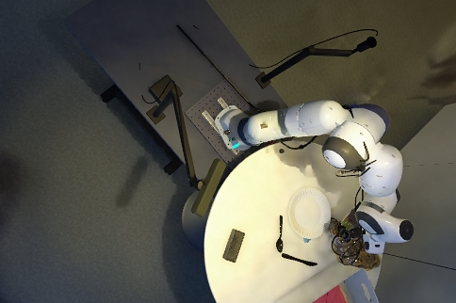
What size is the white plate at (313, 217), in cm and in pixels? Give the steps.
True size ≈ 22.5 cm
Edges: (309, 187), (309, 238)
Apparent size = 238 − 187 = 51 px
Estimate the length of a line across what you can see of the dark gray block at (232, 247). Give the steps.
True size ≈ 12.4 cm
Edges: (228, 260), (238, 230)
Apparent size = √((238 − 228)² + (260 − 230)²) = 32 px
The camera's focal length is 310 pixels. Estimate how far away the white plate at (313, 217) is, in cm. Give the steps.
Depth = focal length × true size ÷ apparent size = 310 × 22.5 ÷ 51 = 136.8 cm
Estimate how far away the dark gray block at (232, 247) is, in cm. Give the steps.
Depth = focal length × true size ÷ apparent size = 310 × 12.4 ÷ 32 = 120.1 cm
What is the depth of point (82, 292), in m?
2.099
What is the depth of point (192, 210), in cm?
87.4
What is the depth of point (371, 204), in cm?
110.6
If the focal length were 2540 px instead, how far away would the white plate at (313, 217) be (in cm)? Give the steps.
Depth = focal length × true size ÷ apparent size = 2540 × 22.5 ÷ 51 = 1120.6 cm
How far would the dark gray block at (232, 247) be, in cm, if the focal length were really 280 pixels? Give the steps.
Depth = focal length × true size ÷ apparent size = 280 × 12.4 ÷ 32 = 108.5 cm
